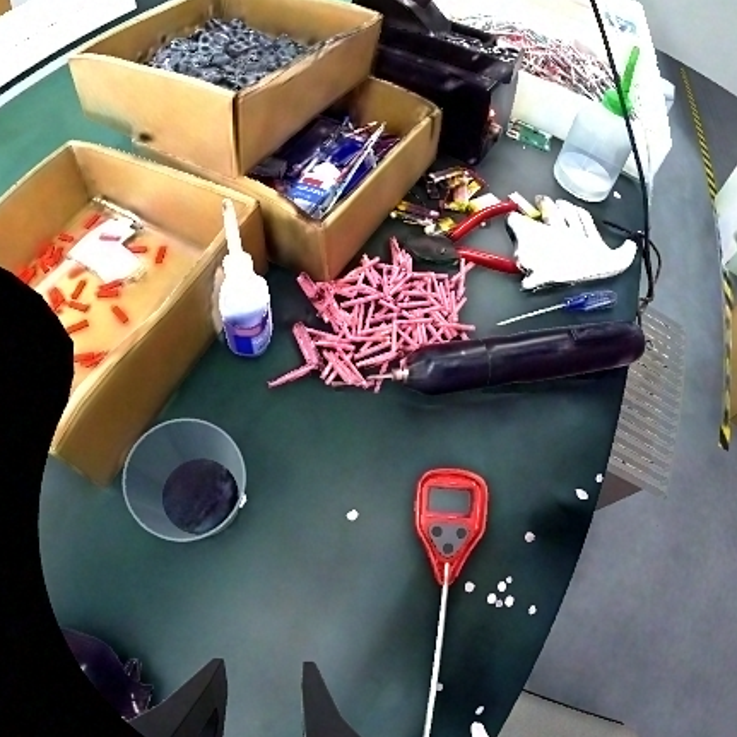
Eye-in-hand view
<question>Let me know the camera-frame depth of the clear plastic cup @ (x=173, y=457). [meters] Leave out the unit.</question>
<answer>0.254</answer>
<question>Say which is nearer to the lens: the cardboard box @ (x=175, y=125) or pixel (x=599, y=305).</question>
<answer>cardboard box @ (x=175, y=125)</answer>
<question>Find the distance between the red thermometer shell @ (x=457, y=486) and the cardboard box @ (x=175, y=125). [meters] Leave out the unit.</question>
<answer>0.306</answer>
